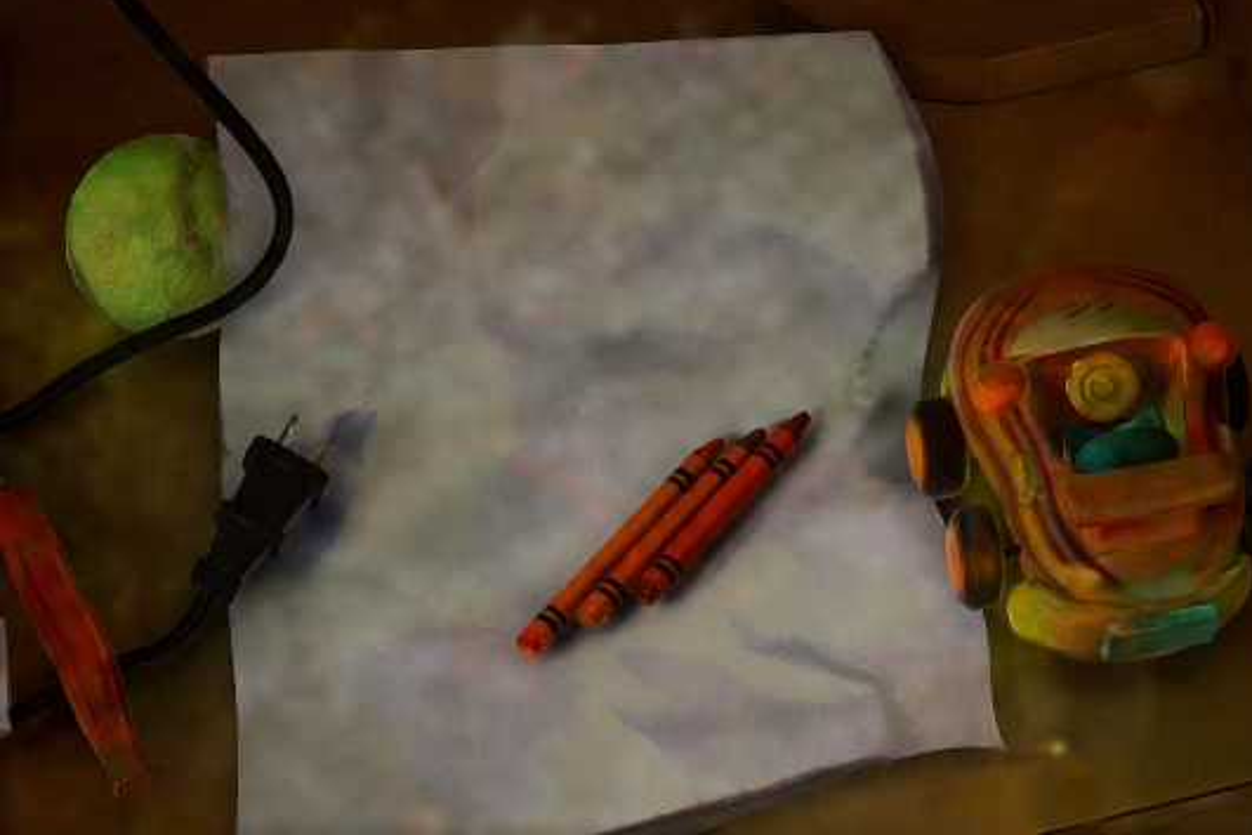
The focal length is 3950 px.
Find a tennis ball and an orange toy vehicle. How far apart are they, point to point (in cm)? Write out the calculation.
Tennis ball: at (142, 208), depth ≈ 115.7 cm
Orange toy vehicle: at (1140, 543), depth ≈ 105.1 cm
Offset in the image plane ≈ 29.8 cm
Depth offset = 115.7 - 105.1 = 10.6 cm
Straight-line distance = sqrt(offset in the image plane^2 + depth offset^2) = sqrt(29.8^2 + 10.6^2) = 31.6 cm
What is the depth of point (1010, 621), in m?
1.08
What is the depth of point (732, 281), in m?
1.19
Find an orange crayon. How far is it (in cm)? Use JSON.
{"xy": [694, 498], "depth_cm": 112.6}
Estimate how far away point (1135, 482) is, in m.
1.05
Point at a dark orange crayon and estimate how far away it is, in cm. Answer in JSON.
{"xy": [795, 428], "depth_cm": 114.2}
